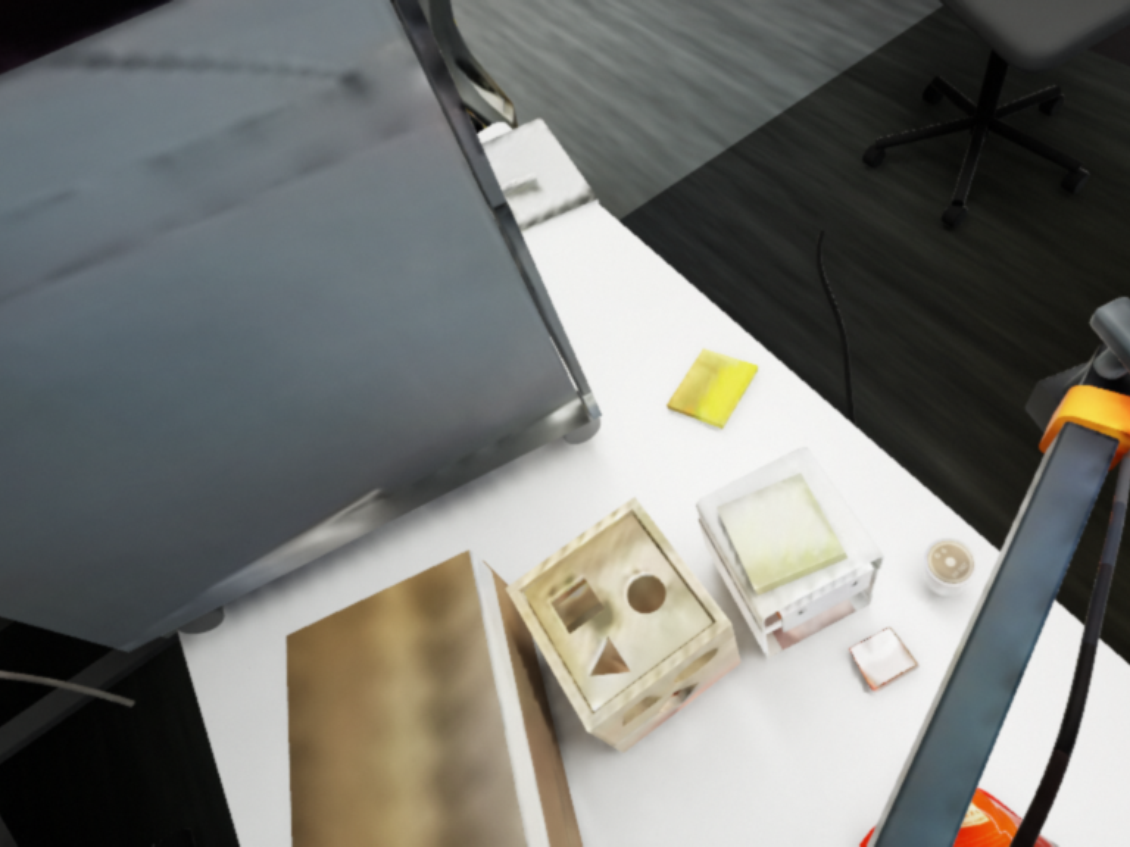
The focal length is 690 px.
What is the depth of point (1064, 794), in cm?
57.0
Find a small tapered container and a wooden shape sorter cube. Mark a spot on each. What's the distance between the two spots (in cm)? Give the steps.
Small tapered container: at (951, 566), depth: about 63.4 cm
Wooden shape sorter cube: at (658, 696), depth: about 58.0 cm
Offset in the image plane: about 28.7 cm
Depth offset = 63.4 - 58.0 = 5.4 cm
Total distance = sqrt(offset in the image plane^2 + depth offset^2) = sqrt(28.7^2 + 5.4^2) = 29.2 cm
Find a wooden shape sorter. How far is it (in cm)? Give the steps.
Position in the image: (686, 622)
Opposite edges: (559, 652), (672, 568)
Size in the image = sqrt((672 - 559)^2 + (652 - 568)^2) = 141 px
Real size: about 11.7 cm
Depth = focal length * real size / size in the image = 690 * 11.7 / 141 = 57.3 cm
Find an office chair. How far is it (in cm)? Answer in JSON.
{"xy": [1039, 40], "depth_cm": 132.5}
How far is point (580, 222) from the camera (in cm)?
103.4
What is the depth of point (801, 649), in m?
0.67
